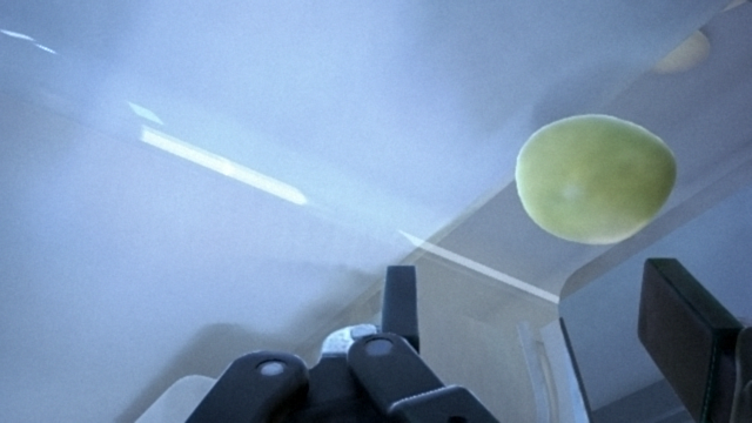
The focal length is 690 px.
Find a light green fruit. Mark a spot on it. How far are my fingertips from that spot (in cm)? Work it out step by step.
Where the fingertips would meet: at (524, 294), depth ≈ 17.0 cm
Light green fruit: at (603, 179), depth ≈ 17.5 cm
Ahead = object depth - fingertip depth = 17.5 - 17.0 = 0.5 cm
Right of the fingertips ≈ 2.1 cm
Down from the fingertips ≈ -2.9 cm
Straight-line distance = sqrt(ahead^2 + right^2 + down^2) = sqrt(0.5^2 + 2.1^2 + (-2.9)^2) = 3.6 cm
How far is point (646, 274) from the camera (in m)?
0.160
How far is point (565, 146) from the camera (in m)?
0.178
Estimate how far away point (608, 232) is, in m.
0.186
